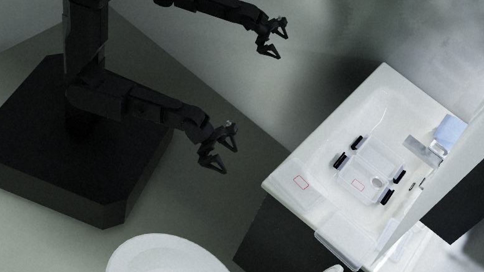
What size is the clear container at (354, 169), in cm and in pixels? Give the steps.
Physical size ≈ 21.9 cm
Edge pixels: (336, 161), (387, 200)
Size in the image = √((387 - 336)² + (200 - 161)²) = 64 px
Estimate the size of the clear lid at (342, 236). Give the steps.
Physical size ≈ 16.1 cm
Edge pixels: (325, 220), (367, 258)
Size in the image = √((367 - 325)² + (258 - 220)²) = 57 px
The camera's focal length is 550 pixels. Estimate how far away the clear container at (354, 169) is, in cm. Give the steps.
Depth = focal length × physical size / size in the image = 550 × 21.9 / 64 = 188.2 cm
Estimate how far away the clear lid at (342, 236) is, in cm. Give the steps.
Depth = focal length × physical size / size in the image = 550 × 16.1 / 57 = 155.4 cm
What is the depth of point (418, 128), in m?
2.042
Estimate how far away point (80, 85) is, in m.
1.535
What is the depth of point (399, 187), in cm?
195.8
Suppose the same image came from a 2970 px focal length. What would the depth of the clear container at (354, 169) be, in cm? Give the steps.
Depth = focal length × physical size / size in the image = 2970 × 21.9 / 64 = 1016.3 cm
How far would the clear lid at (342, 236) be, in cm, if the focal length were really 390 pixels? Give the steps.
Depth = focal length × physical size / size in the image = 390 × 16.1 / 57 = 110.2 cm
